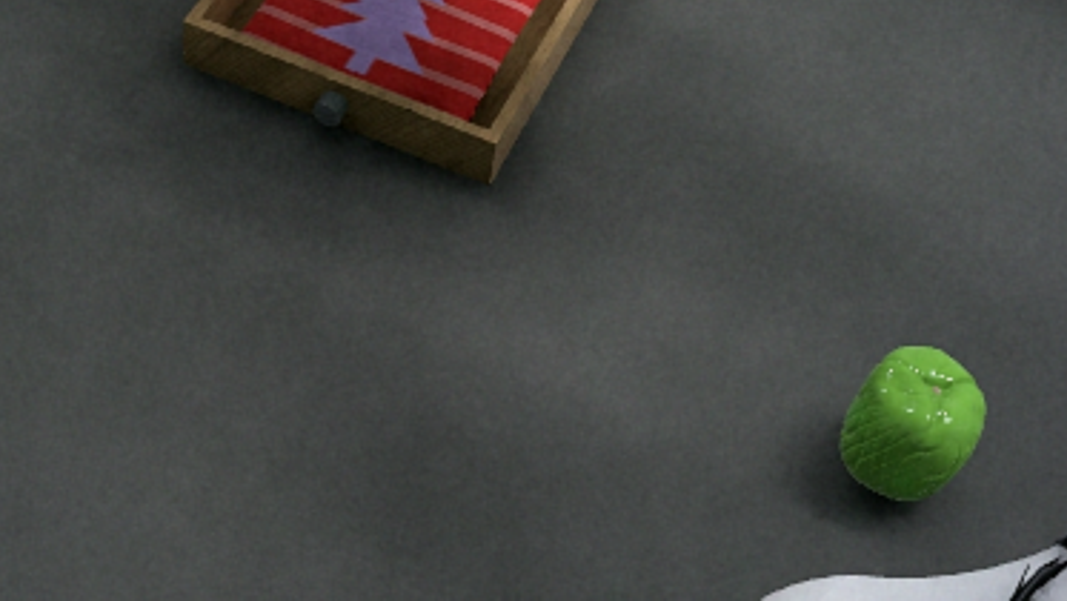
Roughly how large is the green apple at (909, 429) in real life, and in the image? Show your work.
Real size: about 8.2 cm
Opposite edges: (870, 489), (955, 361)
Size in the image = sqrt((955 - 870)^2 + (489 - 361)^2) = 154 px
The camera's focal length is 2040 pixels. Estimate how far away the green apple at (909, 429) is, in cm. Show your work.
Depth = focal length * real size / size in the image = 2040 * 8.2 / 154 = 108.6 cm
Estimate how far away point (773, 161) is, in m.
1.27
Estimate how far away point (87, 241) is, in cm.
120.0
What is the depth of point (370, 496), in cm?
109.8
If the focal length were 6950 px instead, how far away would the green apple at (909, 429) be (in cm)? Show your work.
Depth = focal length * real size / size in the image = 6950 * 8.2 / 154 = 370.1 cm
